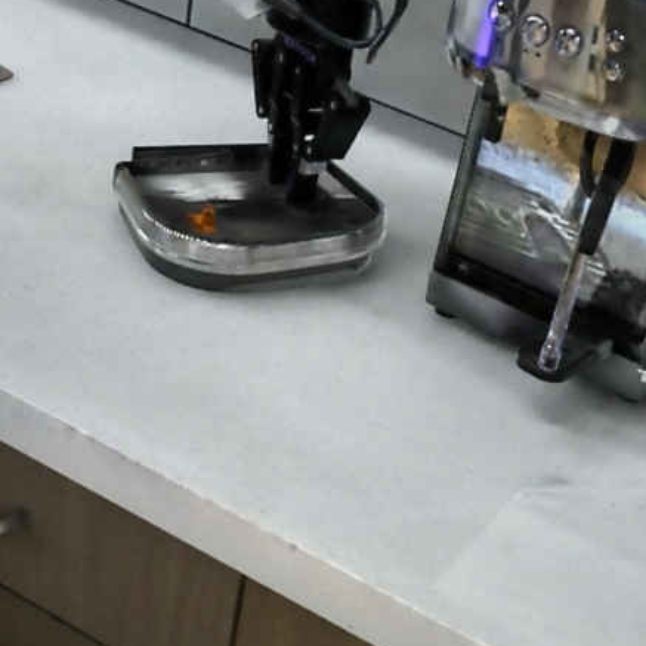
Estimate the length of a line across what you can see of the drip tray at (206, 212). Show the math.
Real size ~ 19.2 cm
Edges: (123, 218), (386, 218)
Size in the image = 386 - 123 = 263 px
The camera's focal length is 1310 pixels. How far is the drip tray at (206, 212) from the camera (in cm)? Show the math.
Depth = focal length * real size / size in the image = 1310 * 19.2 / 263 = 95.6 cm
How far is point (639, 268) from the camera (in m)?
0.89
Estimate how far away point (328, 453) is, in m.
0.79
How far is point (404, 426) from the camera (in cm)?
83.0
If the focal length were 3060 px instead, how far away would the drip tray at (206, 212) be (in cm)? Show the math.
Depth = focal length * real size / size in the image = 3060 * 19.2 / 263 = 223.4 cm
